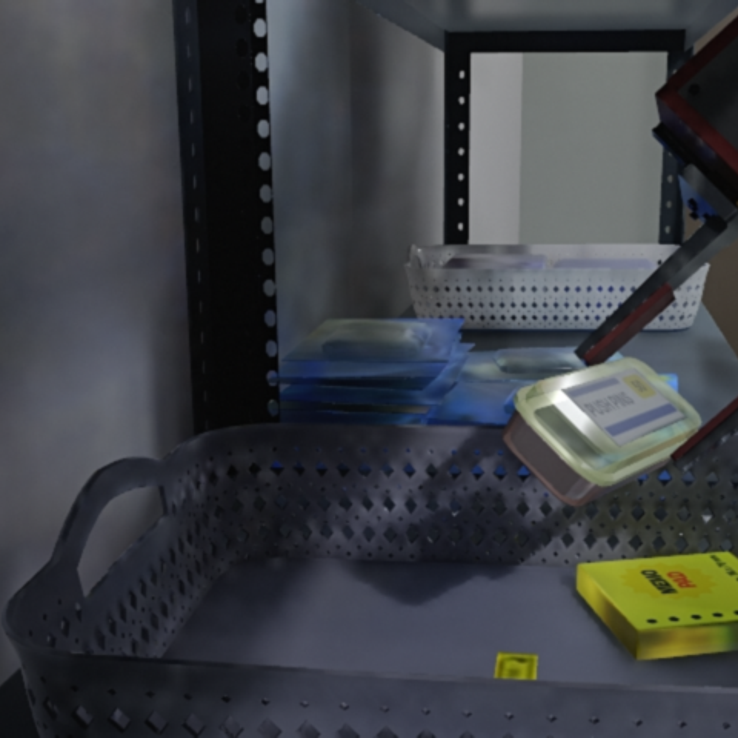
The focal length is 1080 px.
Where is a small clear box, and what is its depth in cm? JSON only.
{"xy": [580, 412], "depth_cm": 36.8}
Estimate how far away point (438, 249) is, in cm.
142.8
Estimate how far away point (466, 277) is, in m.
1.181
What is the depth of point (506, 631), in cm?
48.6
